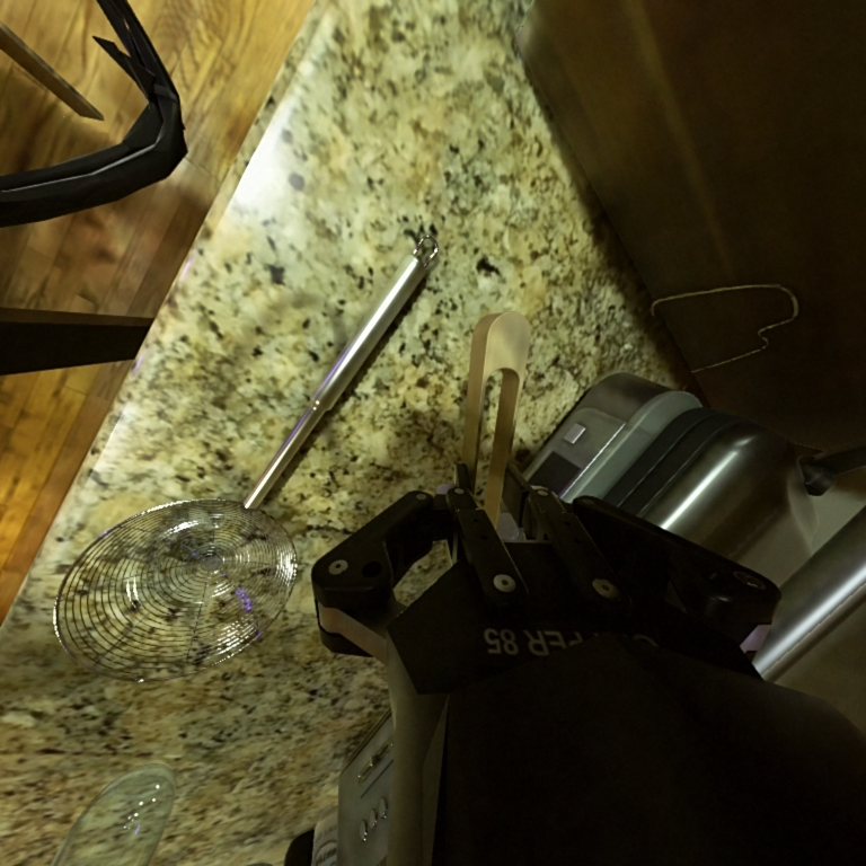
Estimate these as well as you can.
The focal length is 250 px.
**Question:** Tell me the horizontal and vertical moves to align the end effector with the metal utensil at <337, 378>. A rough figure will do. Answer in a sentence.
**Answer:** The horizontal and vertical correction to target the metal utensil at <337, 378> is 0.11 m to the left and 0.06 m up.

**Question:** How far is the metal utensil at <337, 378> in front of your fingers, counting only the direction they point? A rough figure will do. Answer in a sentence.
**Answer:** Along the tool axis, the metal utensil at <337, 378> sits beyond the tool tip by 0.04 m.

